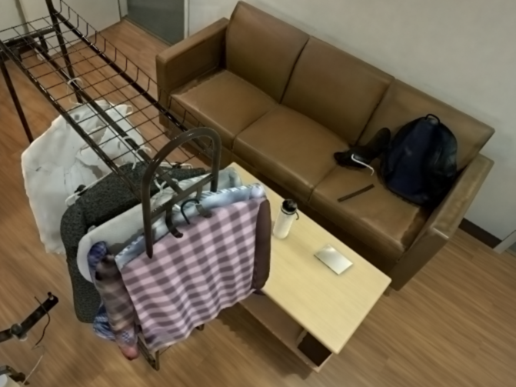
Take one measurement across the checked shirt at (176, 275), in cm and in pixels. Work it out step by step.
True size ≈ 61.0 cm
Opposite edges: (107, 322), (270, 213)
Size in the image = √((270 − 107)² + (322 − 213)²) = 196 px
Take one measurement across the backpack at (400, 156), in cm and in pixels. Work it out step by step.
True size ≈ 41.8 cm
Opposite edges: (384, 184), (423, 117)
Size in the image = √((423 − 384)² + (184 − 117)²) = 78 px
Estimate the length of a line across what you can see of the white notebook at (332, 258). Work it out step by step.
True size ≈ 14.5 cm
Opposite edges: (321, 250), (345, 269)
Size in the image = √((345 − 321)² + (269 − 250)²) = 31 px
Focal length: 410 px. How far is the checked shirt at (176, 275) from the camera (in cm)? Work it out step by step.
Distance = focal length × true size ÷ size in the image = 410 × 61.0 ÷ 196 = 127.6 cm
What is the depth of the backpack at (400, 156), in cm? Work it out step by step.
Distance = focal length × true size ÷ size in the image = 410 × 41.8 ÷ 78 = 219.7 cm
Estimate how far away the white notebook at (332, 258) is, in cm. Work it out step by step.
Distance = focal length × true size ÷ size in the image = 410 × 14.5 ÷ 31 = 191.8 cm
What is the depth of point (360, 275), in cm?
201.3
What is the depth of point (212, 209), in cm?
111.4
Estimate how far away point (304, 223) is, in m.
2.179
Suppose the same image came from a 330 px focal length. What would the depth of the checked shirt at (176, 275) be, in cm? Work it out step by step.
Distance = focal length × true size ÷ size in the image = 330 × 61.0 ÷ 196 = 102.7 cm
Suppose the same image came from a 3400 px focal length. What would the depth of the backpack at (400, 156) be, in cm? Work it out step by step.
Distance = focal length × true size ÷ size in the image = 3400 × 41.8 ÷ 78 = 1822.1 cm
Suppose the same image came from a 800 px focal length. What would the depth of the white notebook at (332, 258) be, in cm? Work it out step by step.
Distance = focal length × true size ÷ size in the image = 800 × 14.5 ÷ 31 = 374.2 cm
